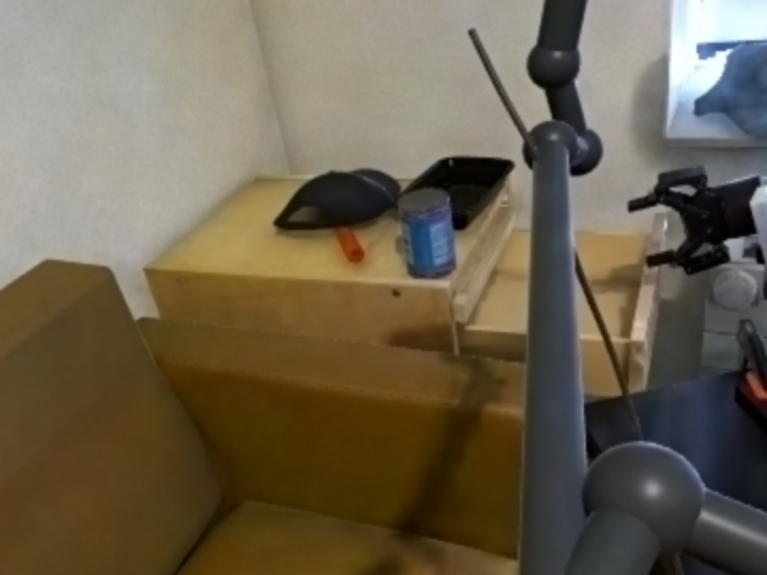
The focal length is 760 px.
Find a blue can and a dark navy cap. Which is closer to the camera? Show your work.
Blue can: pixel (414, 211), depth ≈ 107.4 cm
Dark navy cap: pixel (354, 199), depth ≈ 127.3 cm
Compare the depths: 107.4 < 127.3
Closer to the camera: blue can
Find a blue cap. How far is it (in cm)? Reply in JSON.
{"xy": [746, 79], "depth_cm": 129.8}
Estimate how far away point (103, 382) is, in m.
1.049
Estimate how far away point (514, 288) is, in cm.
141.8
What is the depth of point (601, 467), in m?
0.207
